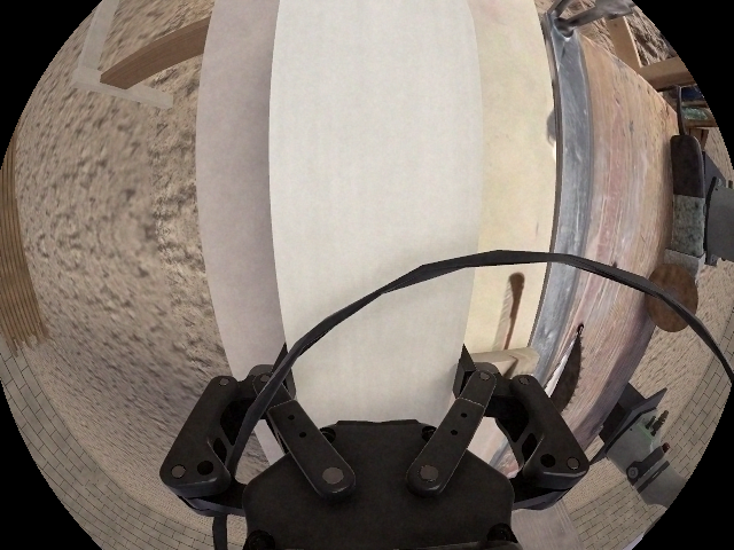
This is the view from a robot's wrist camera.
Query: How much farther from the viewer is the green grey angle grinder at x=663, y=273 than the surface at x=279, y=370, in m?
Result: The green grey angle grinder at x=663, y=273 is 0.117 meters farther back.
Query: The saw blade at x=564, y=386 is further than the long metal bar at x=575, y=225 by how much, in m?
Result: Roughly 0.056 meters farther from the camera.
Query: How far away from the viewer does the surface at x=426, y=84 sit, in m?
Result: I'd say 0.079 meters.
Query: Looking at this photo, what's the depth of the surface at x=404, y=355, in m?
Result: Somewhere near 0.116 meters.
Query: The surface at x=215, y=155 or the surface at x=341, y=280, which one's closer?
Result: That would be the surface at x=341, y=280.
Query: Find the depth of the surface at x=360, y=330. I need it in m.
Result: 0.112 meters or so.
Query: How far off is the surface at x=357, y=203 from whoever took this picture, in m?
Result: About 0.094 meters.
